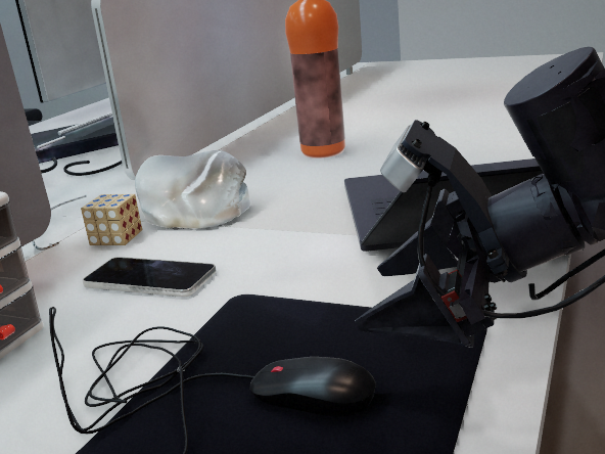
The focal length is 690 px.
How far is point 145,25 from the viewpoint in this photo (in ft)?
3.83

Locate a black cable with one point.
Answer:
(118,402)

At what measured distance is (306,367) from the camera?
0.59 meters

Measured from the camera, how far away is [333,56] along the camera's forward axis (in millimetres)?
1231

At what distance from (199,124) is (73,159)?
33.1 centimetres

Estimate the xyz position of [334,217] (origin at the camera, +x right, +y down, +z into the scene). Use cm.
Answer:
(4.7, -1.4, 100.0)

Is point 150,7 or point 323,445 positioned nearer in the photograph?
point 323,445

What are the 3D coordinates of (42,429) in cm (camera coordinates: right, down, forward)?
(-22.6, 17.6, 59.6)

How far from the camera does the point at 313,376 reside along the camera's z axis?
0.57 m

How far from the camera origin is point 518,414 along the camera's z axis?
552 millimetres

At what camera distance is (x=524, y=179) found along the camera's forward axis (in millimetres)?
681

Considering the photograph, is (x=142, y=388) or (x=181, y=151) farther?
(x=181, y=151)

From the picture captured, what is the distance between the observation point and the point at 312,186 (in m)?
1.14

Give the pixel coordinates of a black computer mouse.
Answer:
[311, 390]

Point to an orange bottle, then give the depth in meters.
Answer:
[315, 76], 1.227 meters

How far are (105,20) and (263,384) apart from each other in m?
0.72

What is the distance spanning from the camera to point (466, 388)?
586 millimetres

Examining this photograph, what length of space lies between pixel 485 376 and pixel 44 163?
115.9 centimetres

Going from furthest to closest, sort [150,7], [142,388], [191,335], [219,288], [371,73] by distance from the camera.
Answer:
[371,73] > [150,7] > [219,288] > [191,335] > [142,388]

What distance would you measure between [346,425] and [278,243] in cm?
40.4

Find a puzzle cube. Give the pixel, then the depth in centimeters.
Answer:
(117,214), 96.1 centimeters
